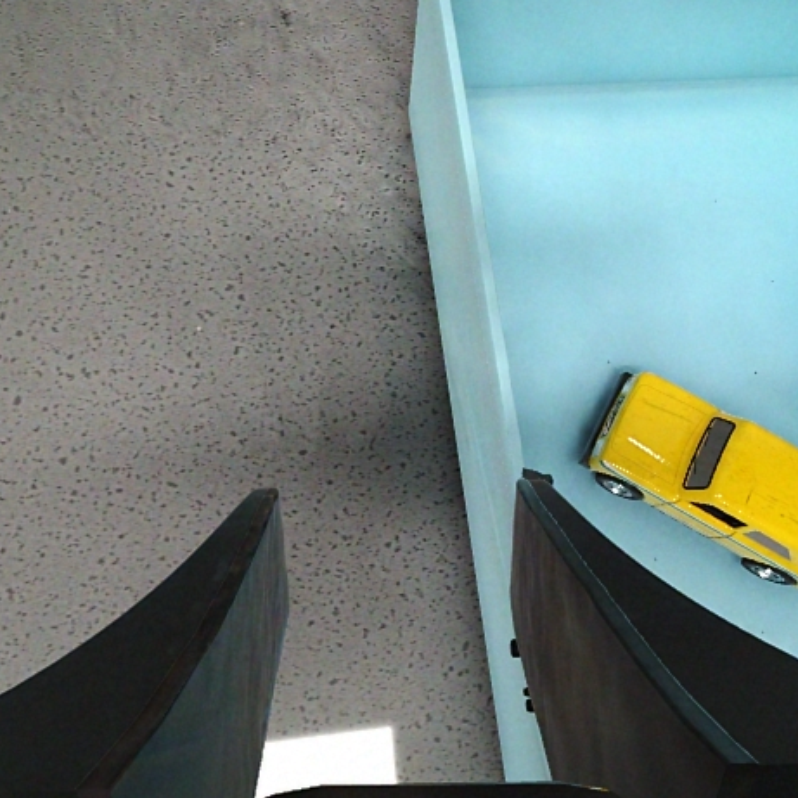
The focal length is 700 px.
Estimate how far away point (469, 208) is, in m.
0.181
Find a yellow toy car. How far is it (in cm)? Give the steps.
Position in the image: (715, 464)
Opposite edges: (701, 534), (762, 427)
Apparent span = √((762 − 701)² + (534 − 427)²) = 123 px
Real span ≈ 4.6 cm
Distance = focal length × real span ÷ apparent span = 700 × 4.6 ÷ 123 = 26.2 cm
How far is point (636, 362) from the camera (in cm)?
28.2
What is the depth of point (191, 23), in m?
0.289
